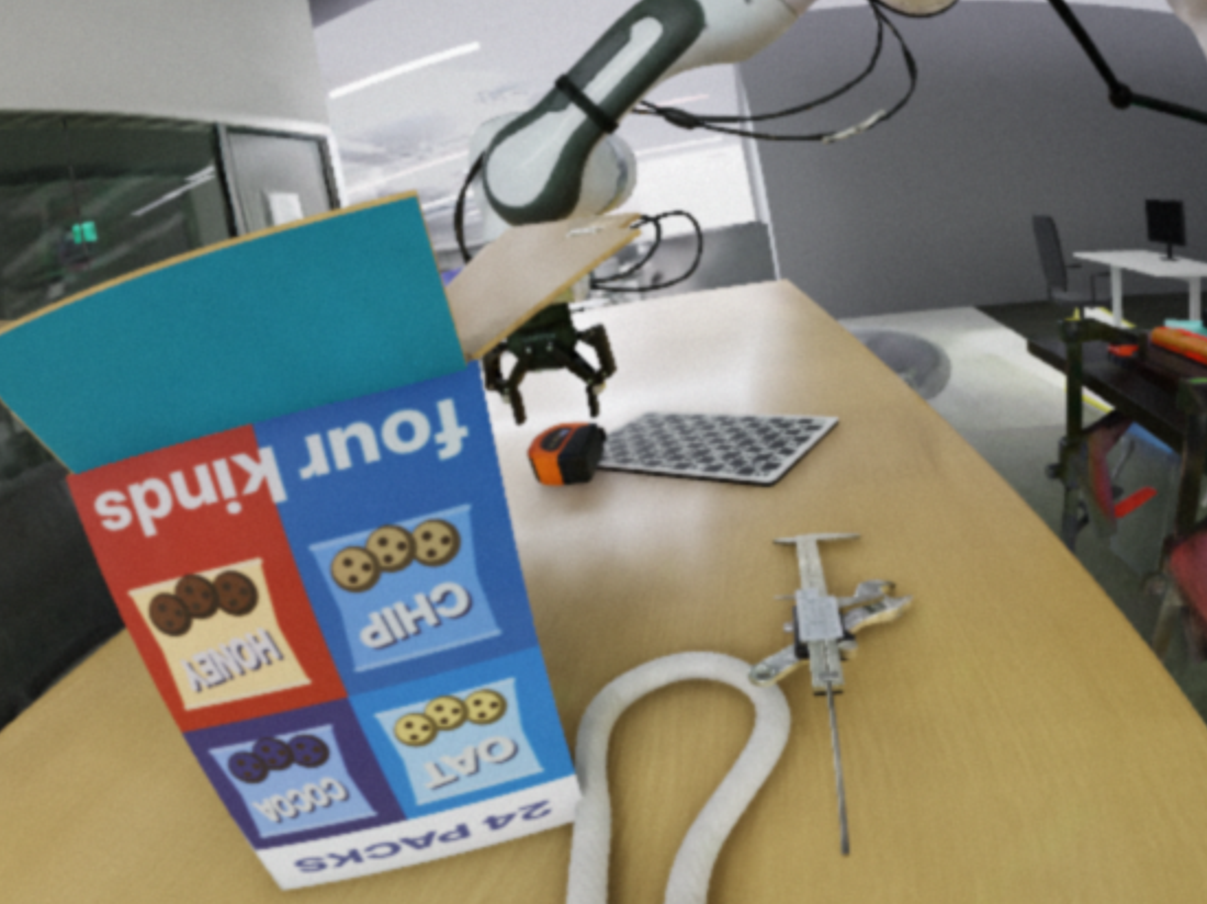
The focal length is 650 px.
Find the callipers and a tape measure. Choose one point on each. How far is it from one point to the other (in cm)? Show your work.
Callipers: pixel (810, 615), depth ≈ 36.8 cm
Tape measure: pixel (551, 459), depth ≈ 73.3 cm
Gap in the image plane ≈ 19.3 cm
Depth gap = 73.3 - 36.8 = 36.5 cm
Straight-line distance = √(gap in the image plane² + depth gap²) = √(19.3² + 36.5²) = 41.3 cm
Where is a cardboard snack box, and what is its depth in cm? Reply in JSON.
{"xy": [310, 492], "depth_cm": 21.6}
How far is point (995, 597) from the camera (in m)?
0.371
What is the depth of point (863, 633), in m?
0.381
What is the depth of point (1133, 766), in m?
0.211
